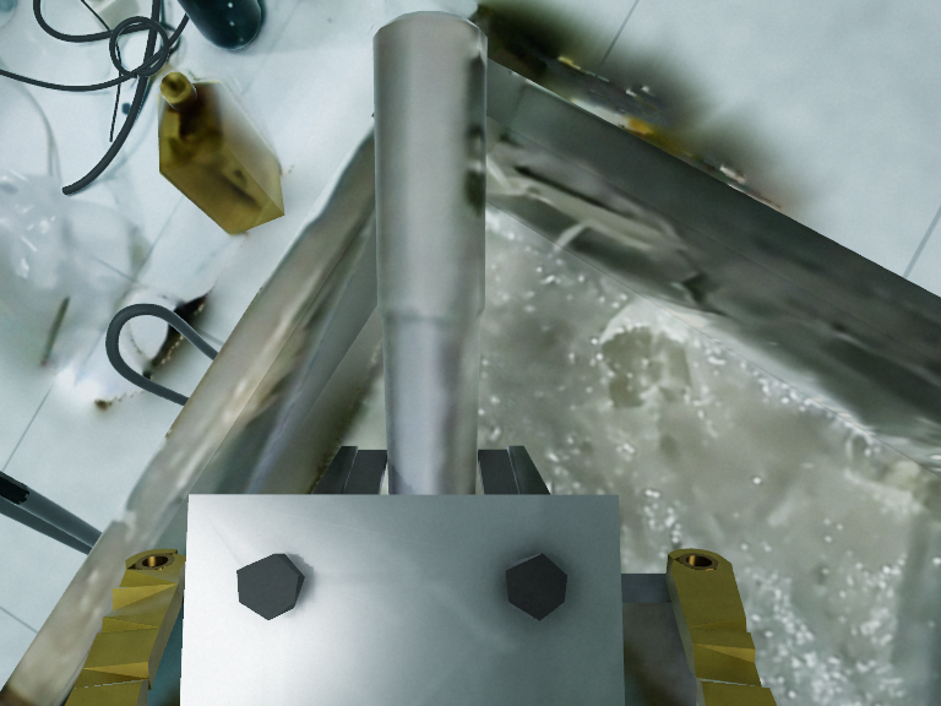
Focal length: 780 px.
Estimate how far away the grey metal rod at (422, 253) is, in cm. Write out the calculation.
Physical size ~ 2.6 cm
Opposite edges: (376, 253), (485, 253)
Apparent size = 485 - 376 = 109 px
Distance = focal length * physical size / apparent size = 780 * 2.6 / 109 = 18.6 cm
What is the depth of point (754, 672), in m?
0.099
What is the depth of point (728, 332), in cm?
25.5
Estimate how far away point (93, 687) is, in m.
0.093
